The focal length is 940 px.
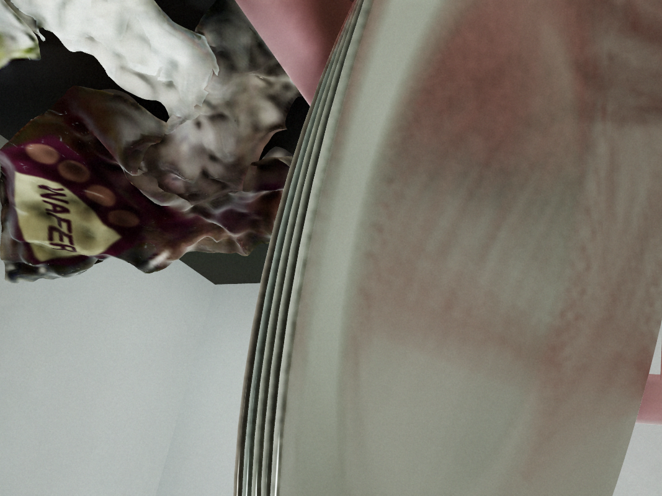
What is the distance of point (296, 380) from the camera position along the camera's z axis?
0.117m

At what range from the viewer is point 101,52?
1.186 ft

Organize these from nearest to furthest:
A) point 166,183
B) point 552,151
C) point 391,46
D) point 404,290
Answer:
1. point 391,46
2. point 404,290
3. point 552,151
4. point 166,183

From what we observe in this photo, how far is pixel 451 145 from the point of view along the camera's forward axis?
19.3 centimetres

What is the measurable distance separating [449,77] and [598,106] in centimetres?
10.0

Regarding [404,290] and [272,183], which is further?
[272,183]

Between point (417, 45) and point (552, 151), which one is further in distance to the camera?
point (552, 151)

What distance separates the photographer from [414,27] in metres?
0.155

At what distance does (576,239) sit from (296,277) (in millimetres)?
187

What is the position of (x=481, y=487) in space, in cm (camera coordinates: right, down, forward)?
(4.0, 6.3, 24.8)

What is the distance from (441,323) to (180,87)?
0.578 feet

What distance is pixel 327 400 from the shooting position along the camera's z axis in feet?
0.495

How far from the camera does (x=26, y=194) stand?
0.374m

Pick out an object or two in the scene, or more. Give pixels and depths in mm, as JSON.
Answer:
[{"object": "dark snack wrapper", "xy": [53, 208], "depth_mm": 373}]

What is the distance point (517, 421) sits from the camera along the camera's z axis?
0.873 feet

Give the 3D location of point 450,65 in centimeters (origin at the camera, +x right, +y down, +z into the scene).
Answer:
(2.3, -3.6, 18.5)

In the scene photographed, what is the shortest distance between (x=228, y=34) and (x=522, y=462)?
0.579 feet

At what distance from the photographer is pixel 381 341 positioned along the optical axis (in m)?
0.182
